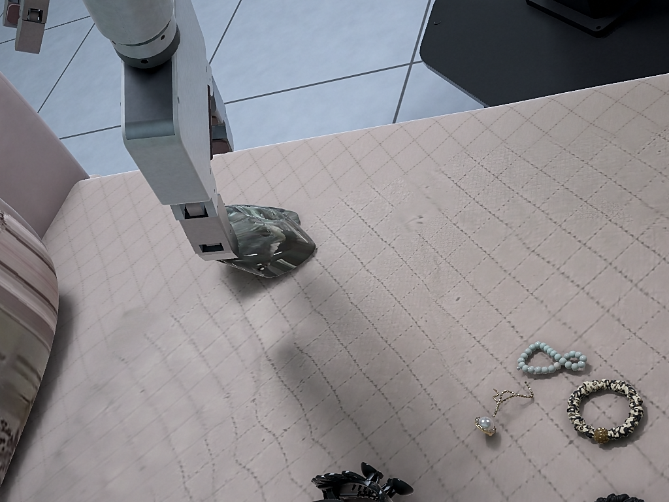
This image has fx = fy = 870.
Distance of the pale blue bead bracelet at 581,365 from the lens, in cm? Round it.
72
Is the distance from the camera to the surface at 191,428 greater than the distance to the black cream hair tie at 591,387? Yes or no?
yes
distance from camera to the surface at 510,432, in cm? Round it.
72
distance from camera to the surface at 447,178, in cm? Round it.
95
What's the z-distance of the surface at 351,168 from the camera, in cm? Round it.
103
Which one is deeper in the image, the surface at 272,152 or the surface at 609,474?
surface at 272,152
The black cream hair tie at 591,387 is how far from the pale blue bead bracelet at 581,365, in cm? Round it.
2
